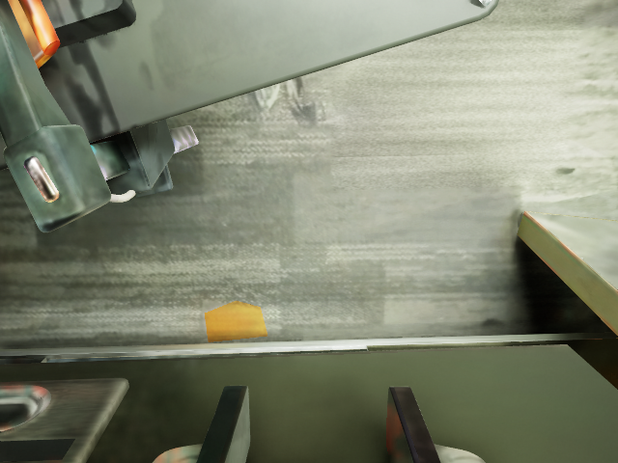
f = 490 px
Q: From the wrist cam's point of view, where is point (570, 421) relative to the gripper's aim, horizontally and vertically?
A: Right by 0.085 m and down by 0.010 m
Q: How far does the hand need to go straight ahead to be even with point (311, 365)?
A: 0.046 m
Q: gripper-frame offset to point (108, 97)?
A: Left by 0.090 m, up by 0.098 m and forward by 0.084 m
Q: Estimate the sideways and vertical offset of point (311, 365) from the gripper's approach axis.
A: Left by 0.002 m and down by 0.010 m
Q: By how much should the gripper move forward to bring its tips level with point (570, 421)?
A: 0.007 m
